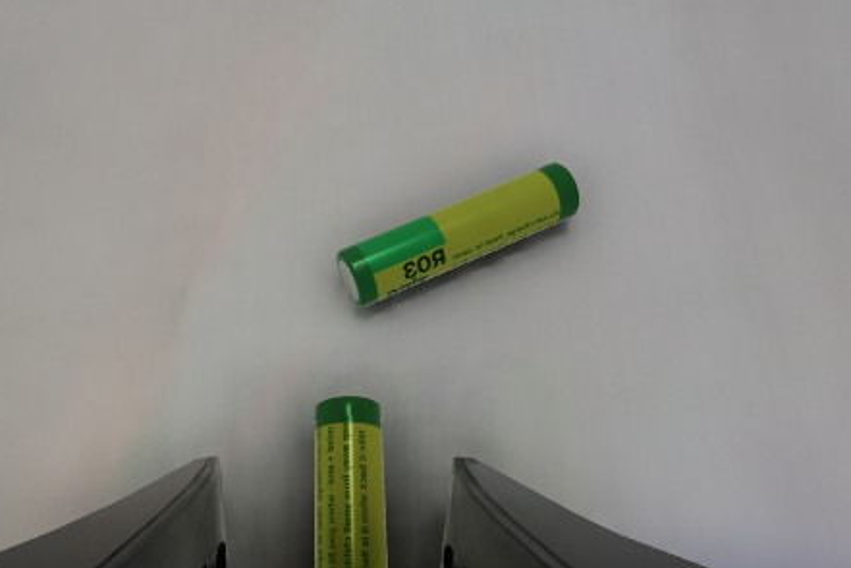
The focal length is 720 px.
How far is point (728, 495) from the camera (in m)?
0.112
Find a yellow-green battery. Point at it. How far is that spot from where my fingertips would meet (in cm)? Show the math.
Where the fingertips would meet: pixel (330, 503), depth ~ 9.7 cm
Yellow-green battery: pixel (508, 215), depth ~ 12.0 cm
Forward = object depth - fingertip depth = 12.0 - 9.7 = 2.3 cm
Right of the fingertips ~ 3.0 cm
Down from the fingertips ~ -4.3 cm
Straight-line distance = sqrt(forward**2 + right**2 + down**2) = sqrt(2.3**2 + 3.0**2 + (-4.3)**2) = 5.7 cm
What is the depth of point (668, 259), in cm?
12.8
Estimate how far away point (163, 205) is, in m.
0.132
